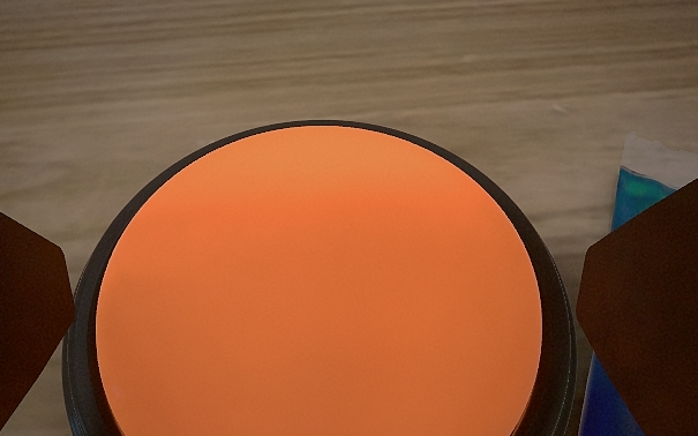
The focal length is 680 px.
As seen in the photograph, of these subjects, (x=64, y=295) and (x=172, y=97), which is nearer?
(x=64, y=295)

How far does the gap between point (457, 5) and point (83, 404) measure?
155 mm

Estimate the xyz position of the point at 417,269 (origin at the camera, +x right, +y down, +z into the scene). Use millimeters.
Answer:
(11, 8, 110)

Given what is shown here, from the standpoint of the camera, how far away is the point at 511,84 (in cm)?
18.7

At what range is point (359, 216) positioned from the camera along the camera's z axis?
116 millimetres

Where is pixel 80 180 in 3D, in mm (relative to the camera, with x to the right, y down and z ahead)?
(-65, -9, 166)

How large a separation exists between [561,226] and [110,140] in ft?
0.371

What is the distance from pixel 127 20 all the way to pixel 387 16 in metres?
0.076

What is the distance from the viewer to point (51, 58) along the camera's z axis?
0.190m

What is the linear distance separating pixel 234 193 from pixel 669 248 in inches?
2.78

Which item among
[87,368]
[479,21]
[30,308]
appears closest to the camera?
[30,308]

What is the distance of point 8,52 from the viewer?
7.51 inches

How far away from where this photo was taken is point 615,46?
0.643 feet

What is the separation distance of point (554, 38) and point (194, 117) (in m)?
0.104

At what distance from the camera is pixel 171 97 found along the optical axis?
18.2 centimetres

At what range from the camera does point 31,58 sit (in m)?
0.190

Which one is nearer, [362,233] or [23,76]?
[362,233]

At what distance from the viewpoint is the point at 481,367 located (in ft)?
0.334

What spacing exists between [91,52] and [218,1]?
0.132 ft

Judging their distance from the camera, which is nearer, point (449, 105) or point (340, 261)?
point (340, 261)

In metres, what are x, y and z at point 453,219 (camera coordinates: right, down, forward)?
(0.018, 0.000, 0.116)

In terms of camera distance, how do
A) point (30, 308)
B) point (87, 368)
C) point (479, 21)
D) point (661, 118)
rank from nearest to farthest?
point (30, 308), point (87, 368), point (661, 118), point (479, 21)

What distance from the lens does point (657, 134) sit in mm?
177
